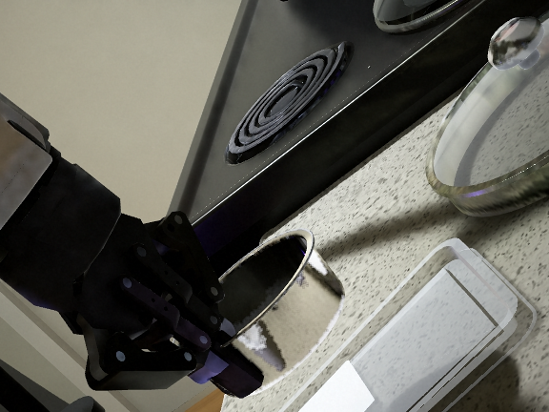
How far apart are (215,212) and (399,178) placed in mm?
204

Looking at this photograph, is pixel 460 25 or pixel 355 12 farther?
pixel 355 12

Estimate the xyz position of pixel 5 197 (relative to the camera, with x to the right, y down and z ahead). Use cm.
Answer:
(-13.0, -0.4, 70.7)

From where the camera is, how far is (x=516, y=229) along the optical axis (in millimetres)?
974

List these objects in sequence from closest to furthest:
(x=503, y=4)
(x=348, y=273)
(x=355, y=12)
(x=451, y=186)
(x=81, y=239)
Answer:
(x=81, y=239), (x=451, y=186), (x=348, y=273), (x=503, y=4), (x=355, y=12)

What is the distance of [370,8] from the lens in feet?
4.841

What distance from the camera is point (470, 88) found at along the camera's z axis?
45.10 inches

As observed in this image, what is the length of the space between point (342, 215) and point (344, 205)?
16mm

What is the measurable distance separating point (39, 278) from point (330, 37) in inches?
30.66

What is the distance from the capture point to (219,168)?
4.721 feet

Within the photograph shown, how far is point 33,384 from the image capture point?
183.3 centimetres

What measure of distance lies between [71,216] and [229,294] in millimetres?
178

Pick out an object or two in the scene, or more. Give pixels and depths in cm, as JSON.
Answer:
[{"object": "glass lid", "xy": [392, 9], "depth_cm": 133.1}]

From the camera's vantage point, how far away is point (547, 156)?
3.135ft

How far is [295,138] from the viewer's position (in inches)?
51.16

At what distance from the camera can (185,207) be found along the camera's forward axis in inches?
55.51

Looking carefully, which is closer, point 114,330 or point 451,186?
point 114,330

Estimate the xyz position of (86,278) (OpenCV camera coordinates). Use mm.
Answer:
(-101, 39, 788)
